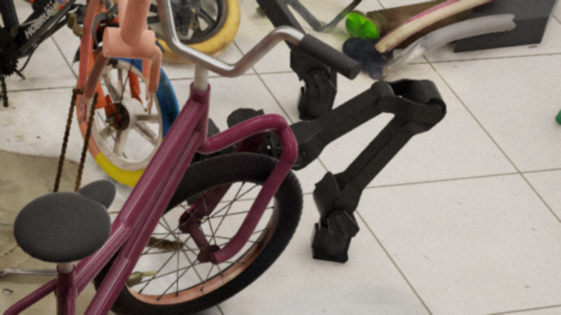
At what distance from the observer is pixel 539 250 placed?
4290 mm

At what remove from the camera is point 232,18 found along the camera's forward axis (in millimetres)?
4617

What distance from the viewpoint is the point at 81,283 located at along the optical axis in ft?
10.808

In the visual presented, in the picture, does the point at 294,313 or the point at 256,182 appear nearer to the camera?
the point at 256,182

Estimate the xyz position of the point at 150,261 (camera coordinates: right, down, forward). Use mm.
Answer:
(-232, 186, 4003)

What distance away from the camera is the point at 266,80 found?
15.043 feet

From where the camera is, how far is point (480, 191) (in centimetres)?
441.6

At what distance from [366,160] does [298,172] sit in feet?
1.122

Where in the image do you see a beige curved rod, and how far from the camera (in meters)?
[411,24], 4.693 meters

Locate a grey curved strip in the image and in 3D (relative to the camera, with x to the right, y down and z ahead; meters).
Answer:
(466, 30), at (0.395, -0.270, 4.747)

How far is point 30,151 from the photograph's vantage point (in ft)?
13.781

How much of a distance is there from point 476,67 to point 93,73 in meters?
1.322

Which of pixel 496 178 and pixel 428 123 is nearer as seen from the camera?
pixel 428 123

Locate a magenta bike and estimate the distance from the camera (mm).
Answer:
(102,251), 3340 mm

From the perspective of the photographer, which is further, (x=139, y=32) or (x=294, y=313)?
(x=294, y=313)

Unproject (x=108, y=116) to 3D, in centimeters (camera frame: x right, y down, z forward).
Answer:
(-31.5, -7.5, 410.3)

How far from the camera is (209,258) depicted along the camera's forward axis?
374.1cm

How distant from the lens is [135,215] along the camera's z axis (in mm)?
3397

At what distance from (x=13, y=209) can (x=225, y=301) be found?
42.5cm

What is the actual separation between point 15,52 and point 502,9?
1.181m
